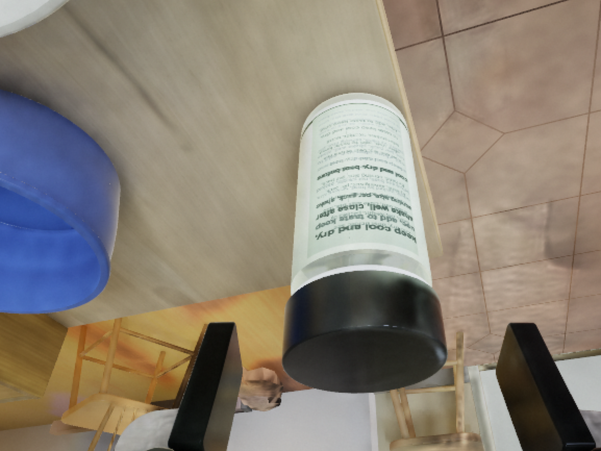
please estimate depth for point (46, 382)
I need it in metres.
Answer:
0.338 metres
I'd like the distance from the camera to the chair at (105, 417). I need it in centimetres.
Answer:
185.8 centimetres
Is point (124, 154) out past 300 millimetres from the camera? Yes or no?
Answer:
no
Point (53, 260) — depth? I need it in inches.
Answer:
10.3 inches
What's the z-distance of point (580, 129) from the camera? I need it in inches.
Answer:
52.7 inches
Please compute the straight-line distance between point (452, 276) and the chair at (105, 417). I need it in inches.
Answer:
57.6 inches
